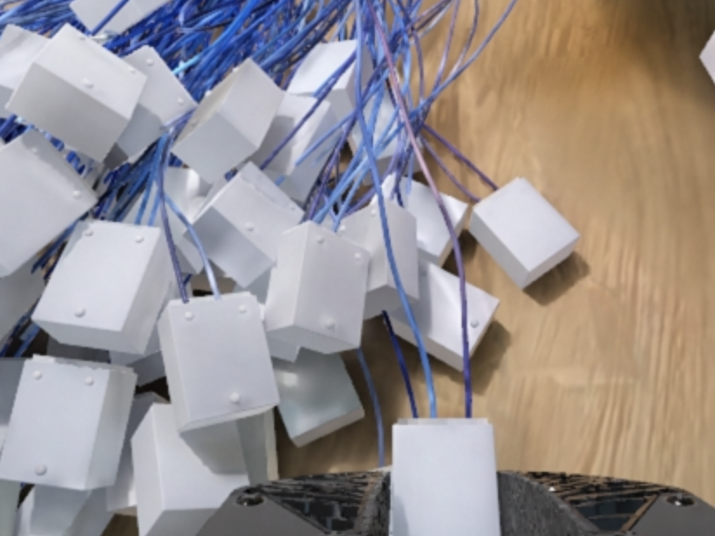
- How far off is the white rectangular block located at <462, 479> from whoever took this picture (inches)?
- 5.5 inches
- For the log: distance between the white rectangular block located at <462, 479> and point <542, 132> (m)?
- 0.166 metres
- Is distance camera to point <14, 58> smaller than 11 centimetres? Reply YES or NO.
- NO
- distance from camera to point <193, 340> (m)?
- 0.162 metres
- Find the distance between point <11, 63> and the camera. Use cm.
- 22.6 centimetres
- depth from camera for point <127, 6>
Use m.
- 0.219 metres
